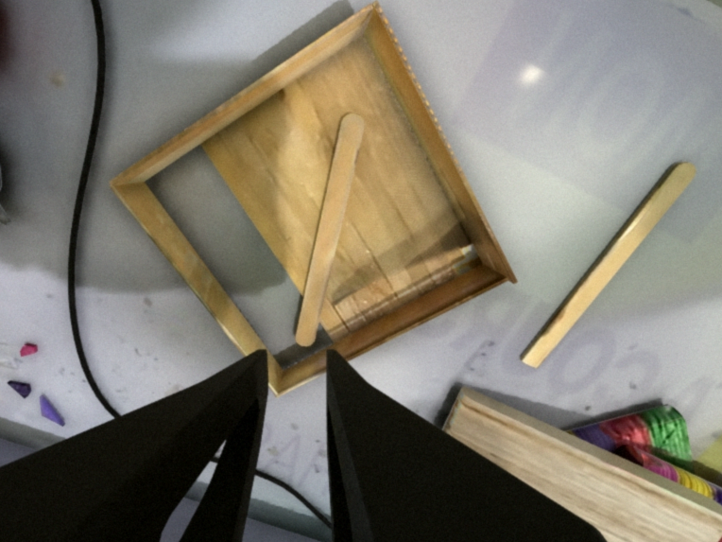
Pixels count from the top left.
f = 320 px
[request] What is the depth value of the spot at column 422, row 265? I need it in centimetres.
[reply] 14.2 centimetres
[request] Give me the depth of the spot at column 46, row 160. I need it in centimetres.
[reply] 11.2 centimetres
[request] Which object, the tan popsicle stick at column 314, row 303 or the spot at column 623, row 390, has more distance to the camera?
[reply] the spot at column 623, row 390
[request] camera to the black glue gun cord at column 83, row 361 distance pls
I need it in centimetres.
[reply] 14.3 centimetres
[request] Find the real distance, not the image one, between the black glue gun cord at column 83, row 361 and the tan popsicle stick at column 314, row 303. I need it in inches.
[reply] 4.6 inches
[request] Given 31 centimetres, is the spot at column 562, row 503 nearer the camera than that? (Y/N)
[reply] Y
